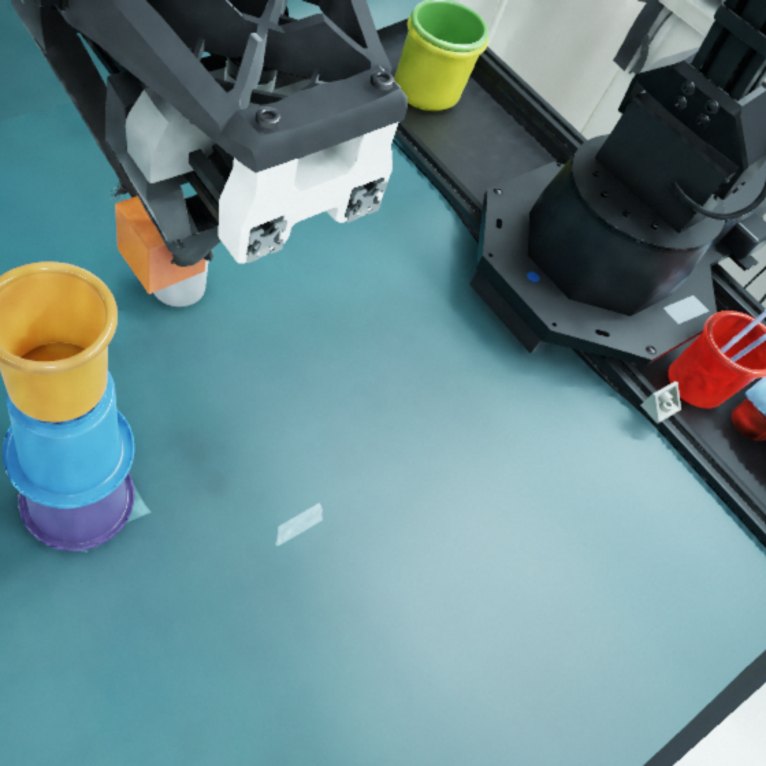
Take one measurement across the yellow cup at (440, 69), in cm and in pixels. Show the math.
Actual size ≈ 6.9 cm
Opposite edges: (401, 56), (467, 78)
Size in the image = √((467 − 401)² + (78 − 56)²) = 70 px
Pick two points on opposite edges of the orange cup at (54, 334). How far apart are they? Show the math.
Actual size ≈ 7.4 cm
Opposite edges: (19, 266), (93, 407)
Size in the image = √((93 − 19)² + (407 − 266)²) = 159 px
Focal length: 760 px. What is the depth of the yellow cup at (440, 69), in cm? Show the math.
Depth = focal length × actual size / size in the image = 760 × 6.9 / 70 = 74.9 cm
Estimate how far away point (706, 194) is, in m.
0.532
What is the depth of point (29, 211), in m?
0.632
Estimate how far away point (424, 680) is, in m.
0.482
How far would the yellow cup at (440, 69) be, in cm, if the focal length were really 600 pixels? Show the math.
Depth = focal length × actual size / size in the image = 600 × 6.9 / 70 = 59.1 cm
